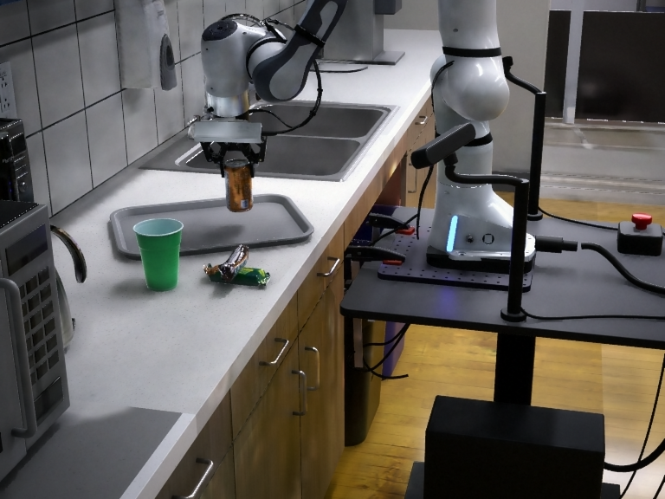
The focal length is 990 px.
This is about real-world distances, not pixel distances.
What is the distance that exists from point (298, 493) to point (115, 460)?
0.953 meters

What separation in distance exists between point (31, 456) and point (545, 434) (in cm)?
108.8

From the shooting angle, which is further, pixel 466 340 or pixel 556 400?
pixel 466 340

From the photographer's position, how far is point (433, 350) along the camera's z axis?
344.9 cm

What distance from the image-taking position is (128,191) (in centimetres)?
241.4

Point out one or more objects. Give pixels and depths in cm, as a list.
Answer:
- can (243, 184): 210.2 cm
- green wrapped snack bar (250, 280): 185.9 cm
- green plastic cup (151, 238): 179.3 cm
- low door (255, 454): 185.5 cm

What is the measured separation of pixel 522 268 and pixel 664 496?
1212 millimetres

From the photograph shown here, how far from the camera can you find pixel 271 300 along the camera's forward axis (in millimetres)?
1808

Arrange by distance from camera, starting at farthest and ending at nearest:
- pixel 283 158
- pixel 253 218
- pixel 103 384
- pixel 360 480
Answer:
pixel 283 158 → pixel 360 480 → pixel 253 218 → pixel 103 384

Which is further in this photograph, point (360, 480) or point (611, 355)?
point (611, 355)

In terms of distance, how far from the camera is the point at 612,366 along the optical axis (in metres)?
3.328

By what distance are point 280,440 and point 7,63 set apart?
94.7 cm

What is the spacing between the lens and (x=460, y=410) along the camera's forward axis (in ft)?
6.918

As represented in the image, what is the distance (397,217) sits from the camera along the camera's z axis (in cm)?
233.2

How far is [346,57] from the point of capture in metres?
3.896

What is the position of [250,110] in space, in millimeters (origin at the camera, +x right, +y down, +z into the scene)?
(-167, -284, 2016)

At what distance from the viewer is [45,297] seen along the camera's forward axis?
1319mm

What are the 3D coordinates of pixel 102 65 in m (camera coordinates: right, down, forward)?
(-0.562, -0.450, 2.415)
